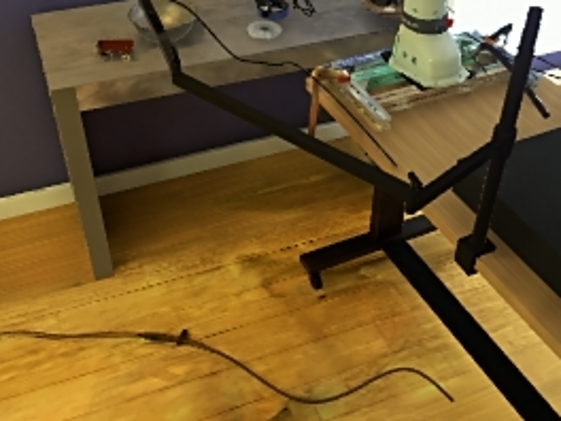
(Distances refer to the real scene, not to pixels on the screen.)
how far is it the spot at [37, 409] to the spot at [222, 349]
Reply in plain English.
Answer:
The straight-line distance between the spot at [37, 409] and the spot at [222, 349] is 0.56 m.
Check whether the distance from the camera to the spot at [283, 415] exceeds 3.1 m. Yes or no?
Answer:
no
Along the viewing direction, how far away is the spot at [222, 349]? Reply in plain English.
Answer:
The distance between the camera and the spot at [222, 349] comes out to 2.32 m.
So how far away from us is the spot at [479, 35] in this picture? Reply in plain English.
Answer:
Along the camera's viewing axis, the spot at [479, 35] is 2.14 m out.
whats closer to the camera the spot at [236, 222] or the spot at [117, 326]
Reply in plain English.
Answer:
Of the spot at [236, 222] and the spot at [117, 326], the lower depth value goes to the spot at [117, 326].
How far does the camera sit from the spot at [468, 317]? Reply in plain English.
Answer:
The range from the camera to the spot at [468, 317] is 2.26 m.
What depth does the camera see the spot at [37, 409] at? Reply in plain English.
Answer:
The spot at [37, 409] is at a depth of 2.16 m.
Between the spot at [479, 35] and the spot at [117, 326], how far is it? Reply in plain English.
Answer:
As the crow flies, the spot at [117, 326] to the spot at [479, 35] is 1.41 m.
